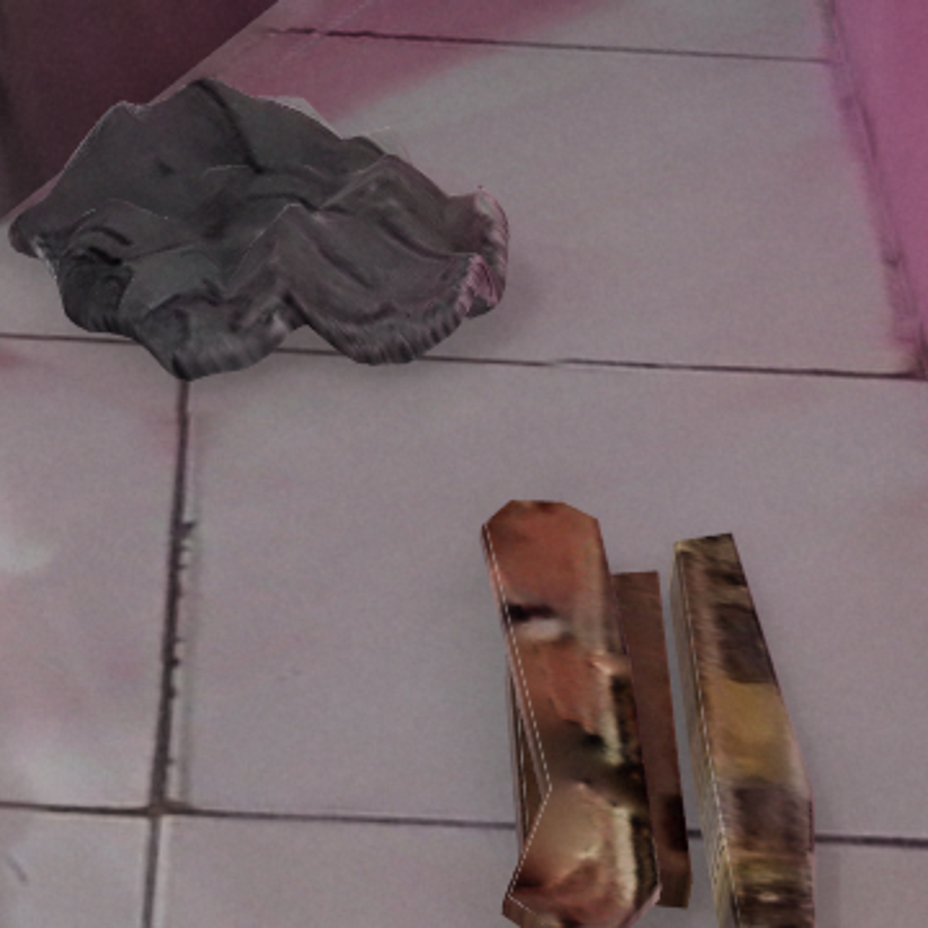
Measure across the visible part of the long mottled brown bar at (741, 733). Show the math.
True size ≈ 3.3 cm
Edges: (688, 743), (793, 725)
Size in pixels = sqrt((793 - 688)^2 + (743 - 725)^2) = 107 px
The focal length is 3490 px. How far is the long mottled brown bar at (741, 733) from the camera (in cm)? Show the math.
Depth = focal length * true size / size in pixels = 3490 * 3.3 / 107 = 107.6 cm
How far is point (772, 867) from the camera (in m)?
1.024
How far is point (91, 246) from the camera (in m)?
1.326
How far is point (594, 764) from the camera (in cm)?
105.9
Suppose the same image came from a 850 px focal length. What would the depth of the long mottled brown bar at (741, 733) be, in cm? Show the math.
Depth = focal length * true size / size in pixels = 850 * 3.3 / 107 = 26.2 cm
